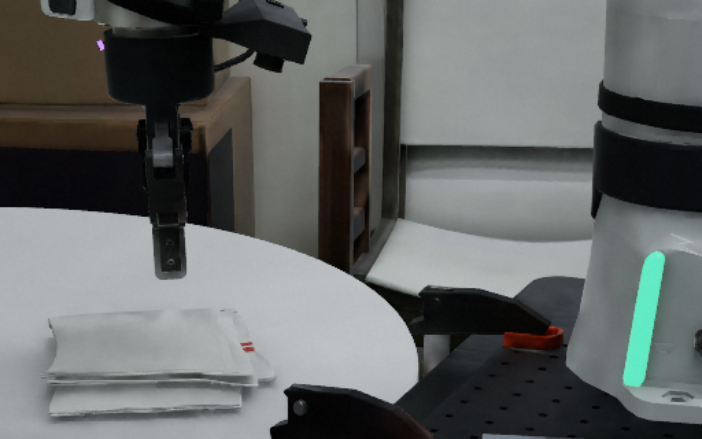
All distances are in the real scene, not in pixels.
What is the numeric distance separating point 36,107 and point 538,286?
1.08 metres

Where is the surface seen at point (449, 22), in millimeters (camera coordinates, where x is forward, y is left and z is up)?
(2250, -134, 268)

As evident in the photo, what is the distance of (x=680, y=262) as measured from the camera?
868 millimetres

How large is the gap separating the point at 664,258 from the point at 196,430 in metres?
0.42

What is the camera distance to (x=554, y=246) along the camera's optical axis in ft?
7.35

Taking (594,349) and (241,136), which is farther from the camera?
(241,136)

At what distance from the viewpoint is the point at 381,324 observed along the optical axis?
1370 millimetres

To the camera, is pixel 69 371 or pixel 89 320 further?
pixel 89 320

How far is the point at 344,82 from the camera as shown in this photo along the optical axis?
75.16 inches

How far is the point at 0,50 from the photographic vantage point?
2.18m

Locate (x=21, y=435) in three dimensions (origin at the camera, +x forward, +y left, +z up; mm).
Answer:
(1148, 229, -150)

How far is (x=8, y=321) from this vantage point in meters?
1.38

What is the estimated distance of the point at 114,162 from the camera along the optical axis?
6.989 ft

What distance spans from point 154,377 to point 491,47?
3.772 ft

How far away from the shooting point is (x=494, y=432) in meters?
0.97

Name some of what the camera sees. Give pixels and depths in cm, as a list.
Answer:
- white cloth (146,347): 125.4 cm

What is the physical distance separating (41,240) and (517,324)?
0.65 m

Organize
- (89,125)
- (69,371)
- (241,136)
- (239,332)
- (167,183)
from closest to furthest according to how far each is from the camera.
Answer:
(167,183) → (69,371) → (239,332) → (89,125) → (241,136)
